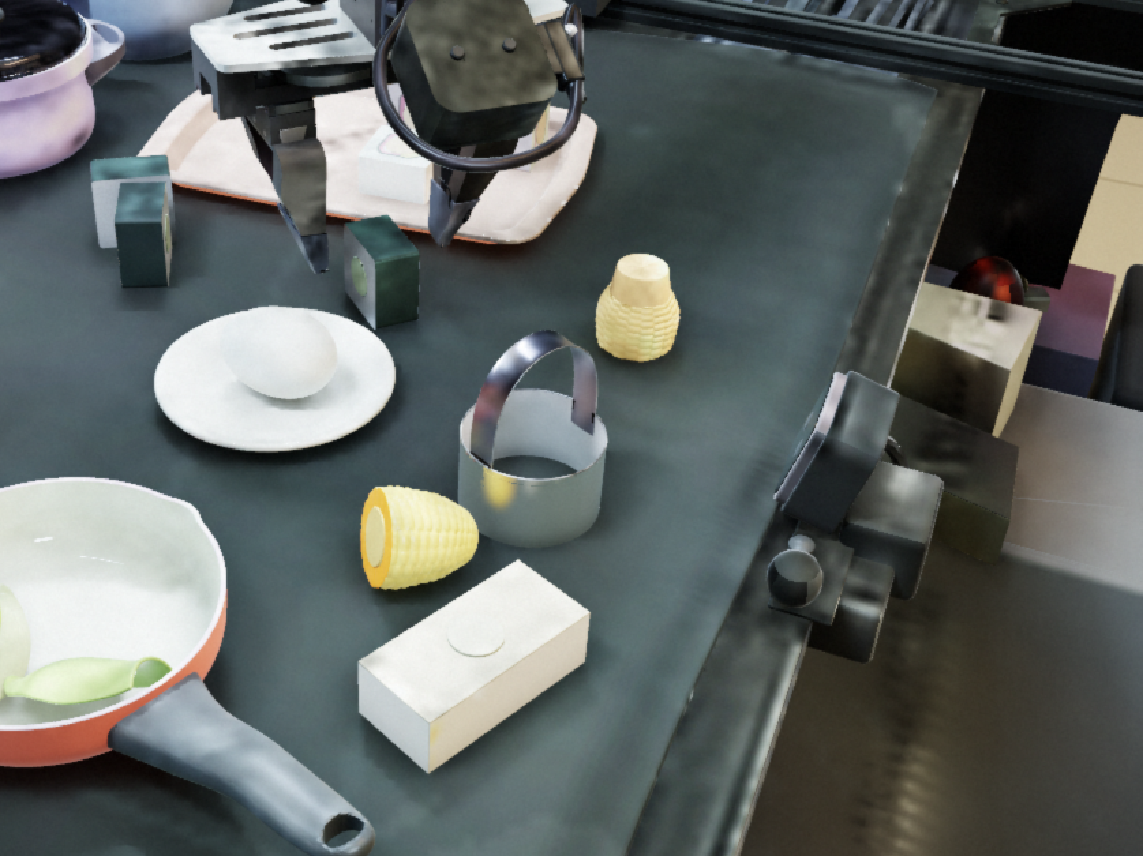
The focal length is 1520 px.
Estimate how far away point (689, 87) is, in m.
0.890
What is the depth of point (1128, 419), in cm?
106.1
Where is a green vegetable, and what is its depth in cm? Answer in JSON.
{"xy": [112, 682], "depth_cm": 46.1}
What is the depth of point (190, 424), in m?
0.602
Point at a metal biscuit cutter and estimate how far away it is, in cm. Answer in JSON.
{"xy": [529, 506], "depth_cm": 55.2}
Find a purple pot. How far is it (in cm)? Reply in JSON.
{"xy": [36, 107], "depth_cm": 76.3}
